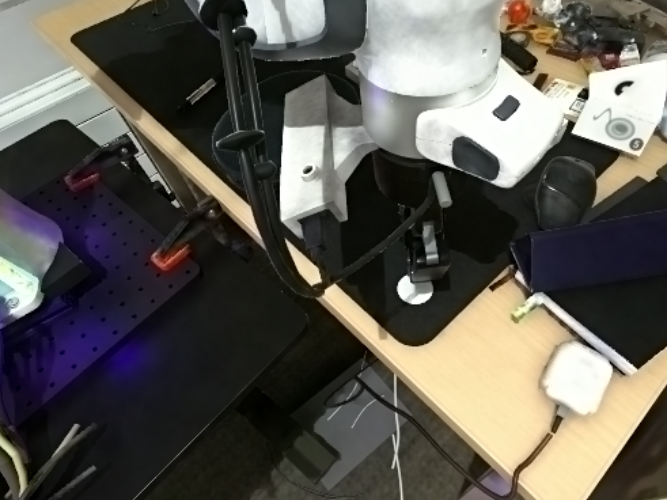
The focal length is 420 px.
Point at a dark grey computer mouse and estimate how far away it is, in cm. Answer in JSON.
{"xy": [559, 204], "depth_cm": 45.2}
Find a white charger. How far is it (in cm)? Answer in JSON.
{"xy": [573, 374], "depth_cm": 36.7}
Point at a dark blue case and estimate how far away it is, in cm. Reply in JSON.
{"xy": [573, 262], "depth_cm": 39.0}
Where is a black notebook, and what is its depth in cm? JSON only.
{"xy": [650, 314], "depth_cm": 38.5}
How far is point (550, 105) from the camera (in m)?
0.257
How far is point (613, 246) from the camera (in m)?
0.385
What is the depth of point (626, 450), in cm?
83.9
